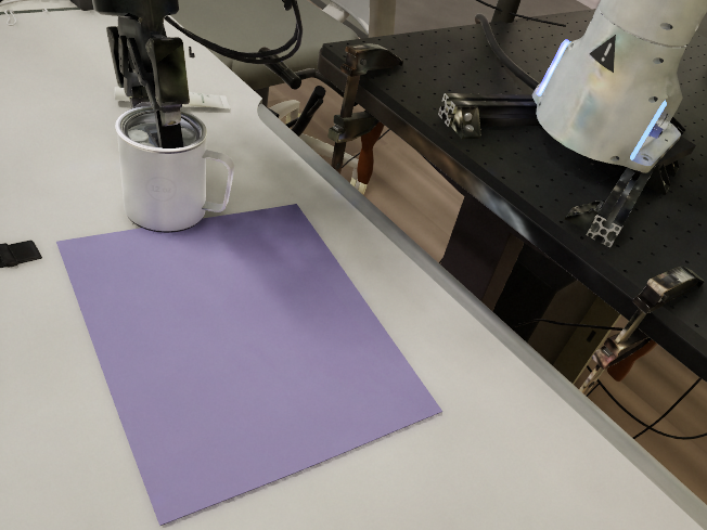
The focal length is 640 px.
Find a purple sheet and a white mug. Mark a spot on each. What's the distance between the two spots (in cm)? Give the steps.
Purple sheet: pixel (265, 307), depth ≈ 64.8 cm
White mug: pixel (167, 206), depth ≈ 66.4 cm
Difference across the image ≈ 14.7 cm
Depth difference = 66.4 − 64.8 = 1.6 cm
Total distance = √(difference across the image² + depth difference²) = √(14.7² + 1.6²) = 14.8 cm
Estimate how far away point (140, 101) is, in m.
0.670
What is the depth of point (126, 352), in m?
0.570
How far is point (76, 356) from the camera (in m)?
0.558
